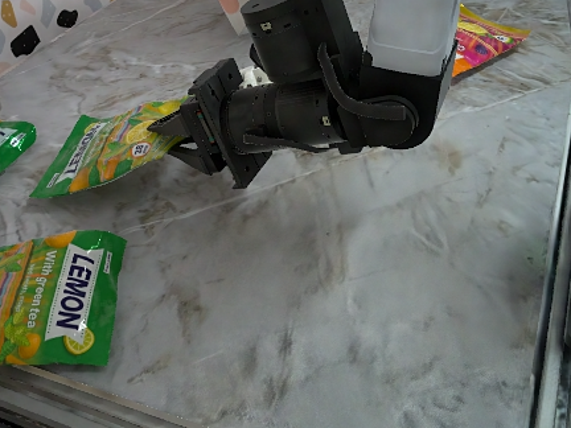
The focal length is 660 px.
Prompt: how far away is the point at <546, 337> from the camera in this shot
Response: 50.6 centimeters

Prompt: Given the point at <448, 136> and the point at <434, 308>, return the one farther from the camera.
Response: The point at <448, 136>

Prompt: Distance, the point at <448, 136> to the point at <532, 98>?
Response: 12.8 centimeters

Prompt: how far between the point at <546, 337> and the point at <431, 149>
Response: 24.2 centimeters

Prompt: How far does the camera sit from the point at <532, 98>?
Response: 75.2 centimeters

Prompt: How far into the scene is the point at <296, 173>, counting from the camera?
Response: 66.3 centimeters

